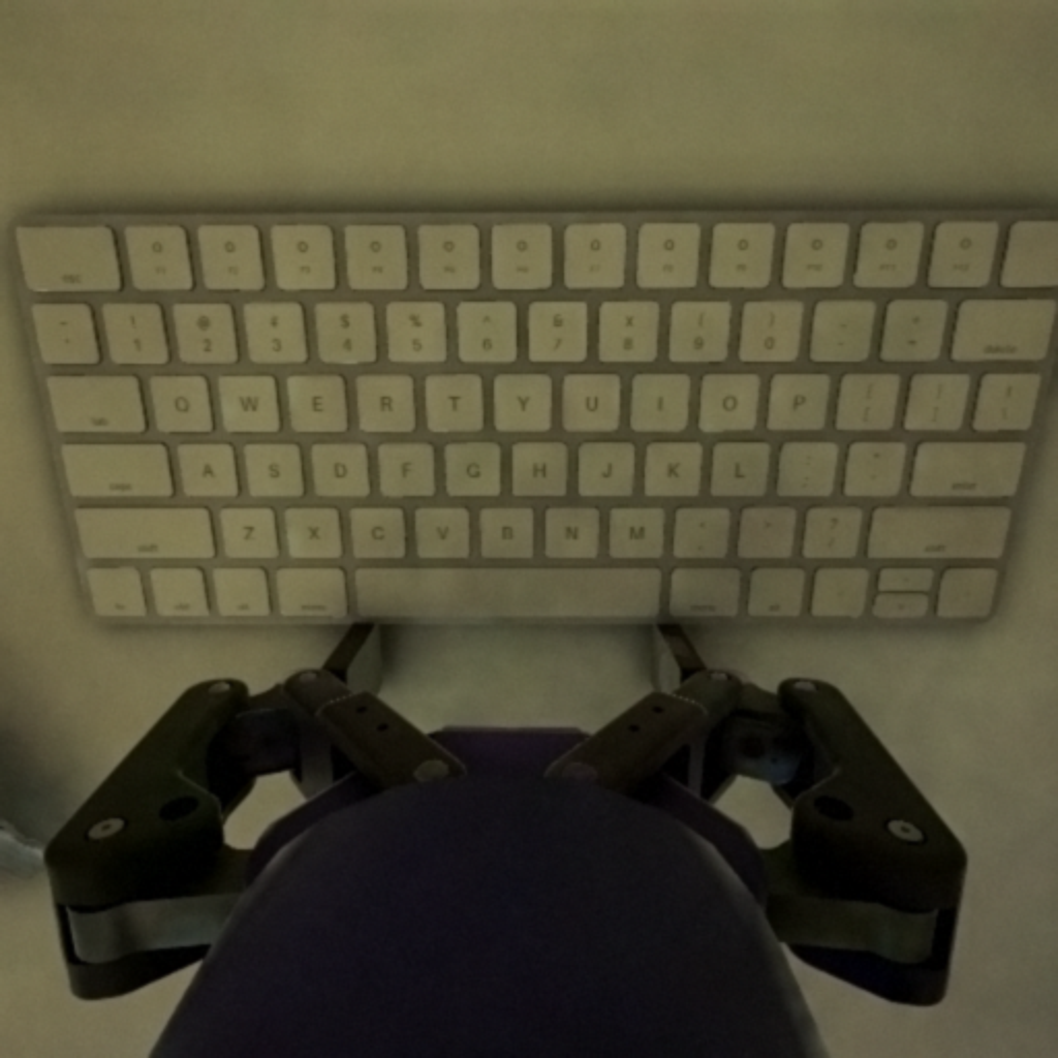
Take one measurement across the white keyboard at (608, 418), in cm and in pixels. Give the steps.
Physical size: about 27.7 cm
Edges: (45, 421), (1041, 416)
Size in pixels = sqrt((1041 - 45)^2 + (421 - 416)^2) = 996 px
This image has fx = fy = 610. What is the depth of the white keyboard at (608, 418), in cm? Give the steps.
Depth = focal length * physical size / size in pixels = 610 * 27.7 / 996 = 17.0 cm
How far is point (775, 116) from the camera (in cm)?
15.9
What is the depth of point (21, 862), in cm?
20.6
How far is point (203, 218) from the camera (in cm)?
15.7
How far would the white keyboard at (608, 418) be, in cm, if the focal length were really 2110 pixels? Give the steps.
Depth = focal length * physical size / size in pixels = 2110 * 27.7 / 996 = 58.7 cm
